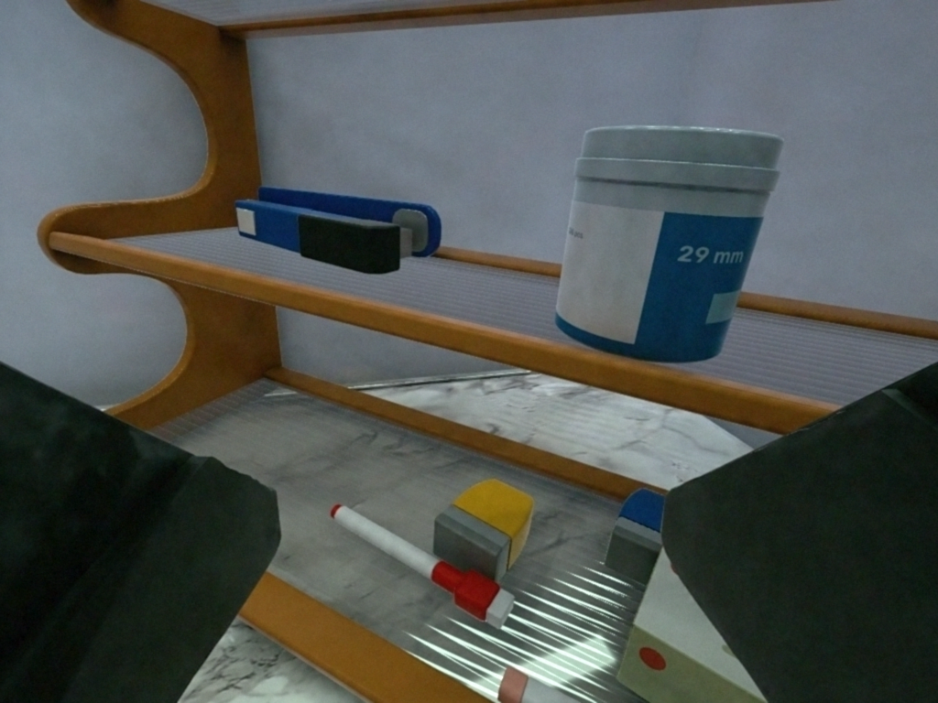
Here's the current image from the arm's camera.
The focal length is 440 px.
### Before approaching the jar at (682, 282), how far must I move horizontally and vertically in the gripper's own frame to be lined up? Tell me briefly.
You'd move 6.6 cm to the right and 3.6 cm up.

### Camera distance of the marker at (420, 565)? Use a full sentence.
The camera is separated from the marker at (420, 565) by 21.9 cm.

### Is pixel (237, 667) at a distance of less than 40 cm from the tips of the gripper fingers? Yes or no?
Yes

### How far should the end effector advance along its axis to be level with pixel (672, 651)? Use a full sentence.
The forward offset of pixel (672, 651) from the gripper's fingertips along the gripper's axis is 5.2 cm.

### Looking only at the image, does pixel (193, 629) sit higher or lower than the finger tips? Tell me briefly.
In the image, pixel (193, 629) appears lower than the finger tips.

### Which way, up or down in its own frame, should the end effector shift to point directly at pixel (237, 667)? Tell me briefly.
Move the gripper down.

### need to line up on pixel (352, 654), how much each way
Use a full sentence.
The sideways and vertical offset from the gripper's axis to pixel (352, 654) is 4.8 cm to the left and 11.9 cm down.

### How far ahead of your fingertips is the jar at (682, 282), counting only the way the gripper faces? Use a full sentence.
The along-axis distance from the fingertips to the jar at (682, 282) works out to 5.3 cm.

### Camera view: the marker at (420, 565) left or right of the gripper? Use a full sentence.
Compared with the jaws, the marker at (420, 565) is off to the left.

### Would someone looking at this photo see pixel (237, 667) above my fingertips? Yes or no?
No.

